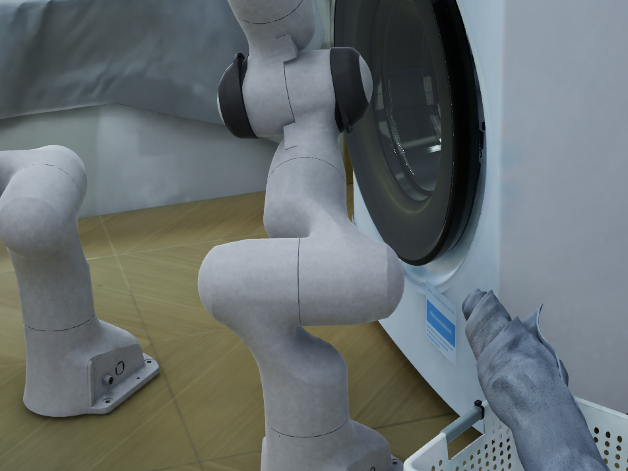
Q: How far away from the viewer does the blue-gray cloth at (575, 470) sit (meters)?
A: 1.41
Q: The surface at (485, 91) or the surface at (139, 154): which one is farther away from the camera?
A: surface at (139, 154)
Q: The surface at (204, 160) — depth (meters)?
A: 2.75
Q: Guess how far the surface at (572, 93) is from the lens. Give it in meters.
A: 1.63
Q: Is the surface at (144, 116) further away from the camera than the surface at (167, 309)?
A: yep
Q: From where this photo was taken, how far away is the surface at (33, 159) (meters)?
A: 1.89
